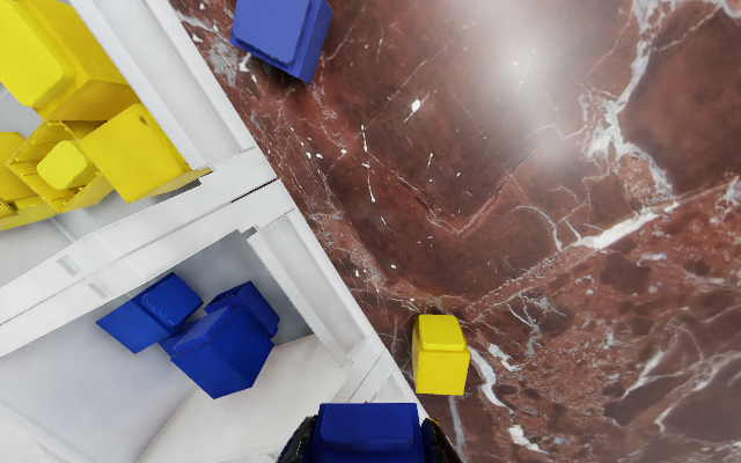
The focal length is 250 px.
teleop check: sideways distance from claw to the blue toy brick near (222, 336) in m? Roughly is fine. Answer: 0.09m to the left, roughly.
Which way is the yellow toy brick near (440, 333) from the fingertips, left or right, and how far in m? Roughly is fine. Answer: 0.05m to the right, more or less.
